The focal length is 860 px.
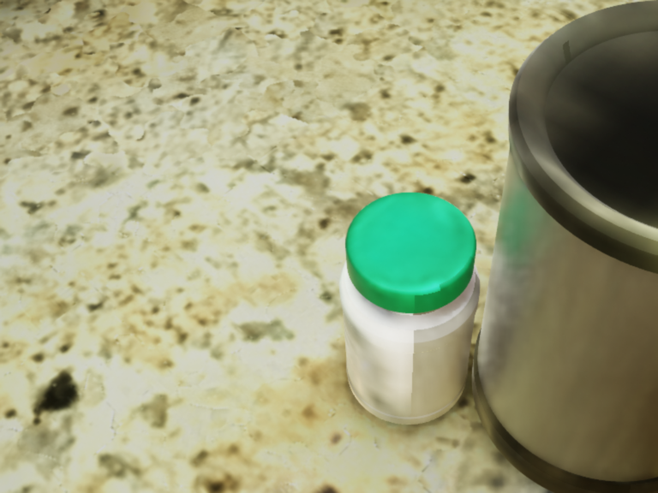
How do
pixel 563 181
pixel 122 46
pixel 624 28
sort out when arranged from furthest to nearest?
pixel 122 46 → pixel 624 28 → pixel 563 181

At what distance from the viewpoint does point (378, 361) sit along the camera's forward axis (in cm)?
28.1

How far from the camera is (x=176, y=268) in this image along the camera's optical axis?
0.366 metres

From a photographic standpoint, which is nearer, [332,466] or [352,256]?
[352,256]

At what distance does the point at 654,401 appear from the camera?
0.236 m

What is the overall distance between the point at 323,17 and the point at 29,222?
190 mm

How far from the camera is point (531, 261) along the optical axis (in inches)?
8.82

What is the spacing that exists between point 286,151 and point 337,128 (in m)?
0.028

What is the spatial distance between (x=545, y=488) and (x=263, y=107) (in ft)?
0.739

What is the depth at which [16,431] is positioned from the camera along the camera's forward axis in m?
0.323

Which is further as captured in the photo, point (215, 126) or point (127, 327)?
point (215, 126)

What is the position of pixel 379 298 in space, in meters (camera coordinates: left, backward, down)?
(-0.015, -0.256, 0.015)

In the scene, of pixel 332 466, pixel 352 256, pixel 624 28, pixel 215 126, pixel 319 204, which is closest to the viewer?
pixel 624 28

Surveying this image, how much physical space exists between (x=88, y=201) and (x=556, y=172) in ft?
0.827

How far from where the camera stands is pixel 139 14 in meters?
0.474

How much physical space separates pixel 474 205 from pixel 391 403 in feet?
0.373

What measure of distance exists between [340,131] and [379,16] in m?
0.088

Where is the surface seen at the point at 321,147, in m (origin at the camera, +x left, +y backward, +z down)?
(0.003, -0.404, -0.047)

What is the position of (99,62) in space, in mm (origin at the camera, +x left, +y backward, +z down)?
(121, -451, -97)

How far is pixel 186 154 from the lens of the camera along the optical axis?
0.406m

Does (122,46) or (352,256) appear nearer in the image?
(352,256)

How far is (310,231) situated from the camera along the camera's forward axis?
374 millimetres

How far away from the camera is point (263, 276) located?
36.0cm
